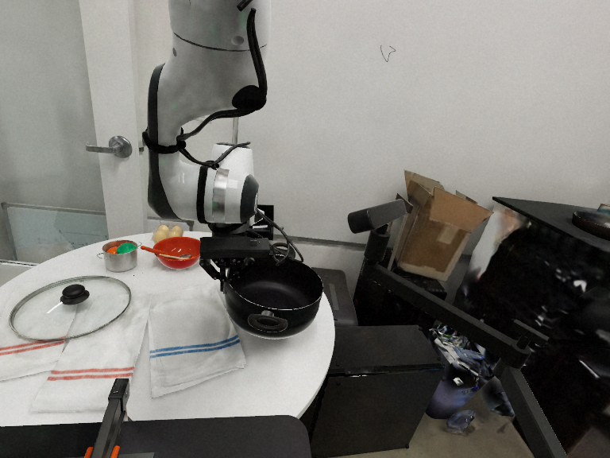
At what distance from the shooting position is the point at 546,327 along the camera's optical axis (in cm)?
126.4

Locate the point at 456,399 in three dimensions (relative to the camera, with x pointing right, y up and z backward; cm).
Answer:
(65.7, -74.0, -131.1)

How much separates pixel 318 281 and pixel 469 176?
122.8cm

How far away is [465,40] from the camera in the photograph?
4.377ft

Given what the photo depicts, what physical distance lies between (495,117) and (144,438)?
1775mm

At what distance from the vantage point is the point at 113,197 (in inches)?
53.09

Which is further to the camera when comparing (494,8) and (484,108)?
(484,108)

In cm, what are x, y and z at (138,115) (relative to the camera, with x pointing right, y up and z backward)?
(-68.1, 46.3, -123.5)

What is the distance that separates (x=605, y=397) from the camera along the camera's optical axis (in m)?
1.090

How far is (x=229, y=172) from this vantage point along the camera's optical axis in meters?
0.513

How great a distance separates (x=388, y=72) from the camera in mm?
1370

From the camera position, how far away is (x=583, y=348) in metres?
1.264

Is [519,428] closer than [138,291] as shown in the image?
No

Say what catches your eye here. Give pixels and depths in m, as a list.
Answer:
- carton [438, 245]: 1.332 m
- white towel [182, 322]: 0.783 m
- small silver pot [117, 262]: 0.911 m
- glass pot lid [58, 313]: 0.706 m

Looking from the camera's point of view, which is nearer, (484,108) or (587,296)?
(587,296)

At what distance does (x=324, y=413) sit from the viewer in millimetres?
1066

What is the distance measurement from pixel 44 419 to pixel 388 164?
150.6 cm

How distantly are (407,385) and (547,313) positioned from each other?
694 mm
